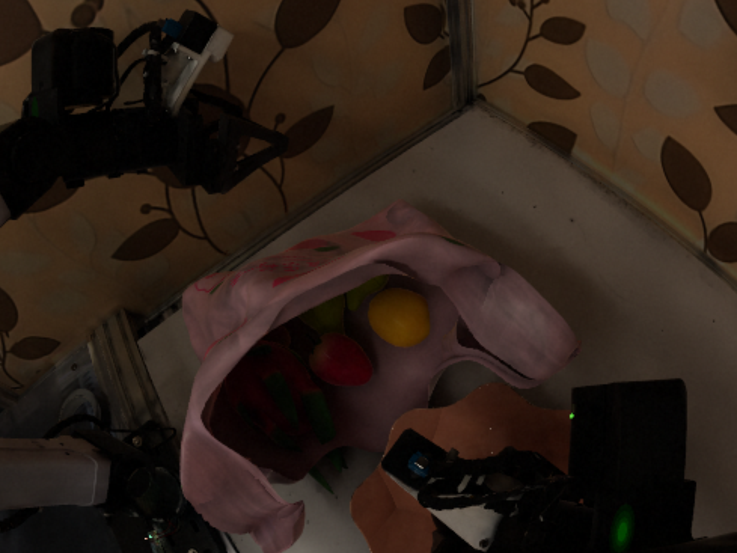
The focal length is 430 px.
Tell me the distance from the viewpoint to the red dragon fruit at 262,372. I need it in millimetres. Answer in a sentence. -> The picture puts the red dragon fruit at 262,372 at a depth of 421 mm.
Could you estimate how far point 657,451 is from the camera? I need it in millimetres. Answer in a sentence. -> Point 657,451 has a depth from the camera of 146 mm.
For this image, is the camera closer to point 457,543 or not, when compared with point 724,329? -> yes
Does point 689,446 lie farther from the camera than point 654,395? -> yes
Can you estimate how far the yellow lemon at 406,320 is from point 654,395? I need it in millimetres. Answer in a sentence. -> The distance separating point 654,395 and the yellow lemon at 406,320 is roughly 311 mm.
